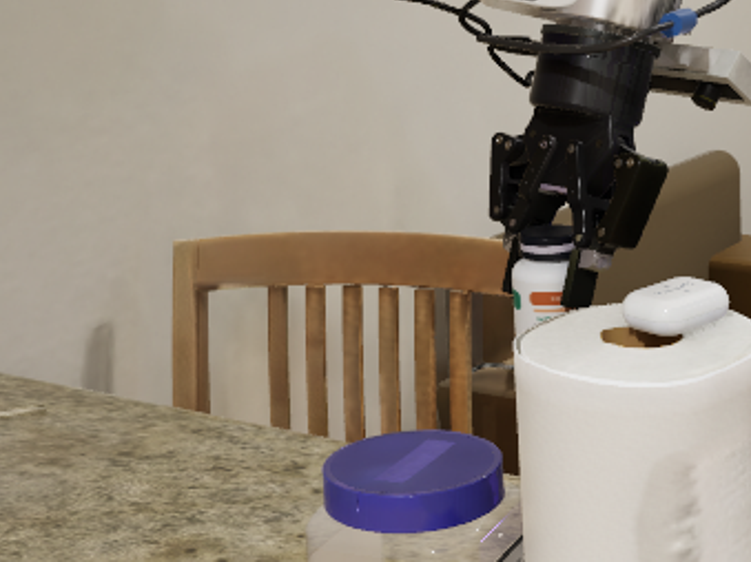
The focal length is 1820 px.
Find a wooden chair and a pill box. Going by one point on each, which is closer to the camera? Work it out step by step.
Wooden chair: pixel (224, 257), depth ~ 215.1 cm
Pill box: pixel (703, 304), depth ~ 103.4 cm
Comparison: 103.4 < 215.1
Closer to the camera: pill box
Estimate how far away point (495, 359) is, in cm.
274.2
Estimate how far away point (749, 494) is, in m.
1.013
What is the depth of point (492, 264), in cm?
206.9
